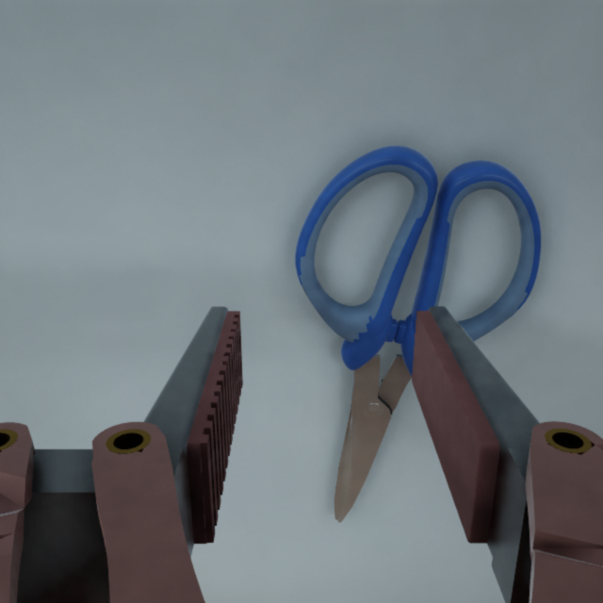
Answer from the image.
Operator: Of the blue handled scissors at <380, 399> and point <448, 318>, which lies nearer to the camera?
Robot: point <448, 318>
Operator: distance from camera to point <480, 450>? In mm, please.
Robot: 95
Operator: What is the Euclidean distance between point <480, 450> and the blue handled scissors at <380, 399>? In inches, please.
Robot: 4.7
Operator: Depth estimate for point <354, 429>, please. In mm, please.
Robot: 222
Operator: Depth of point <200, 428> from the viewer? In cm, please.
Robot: 9.9
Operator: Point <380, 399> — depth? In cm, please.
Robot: 21.4
